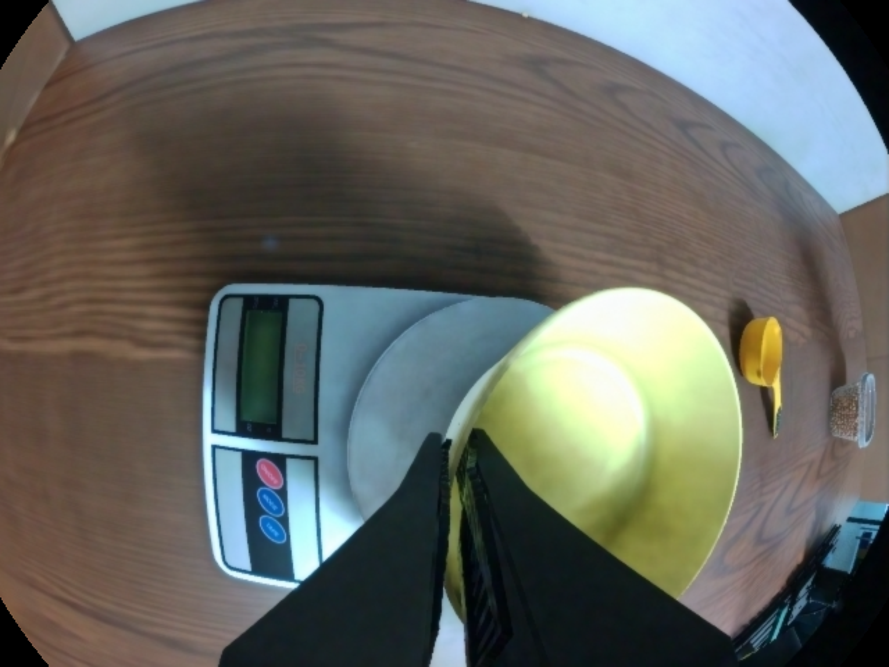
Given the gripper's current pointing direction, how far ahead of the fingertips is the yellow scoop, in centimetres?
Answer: Still 11.7 cm.
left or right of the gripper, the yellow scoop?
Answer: Right, no doubt.
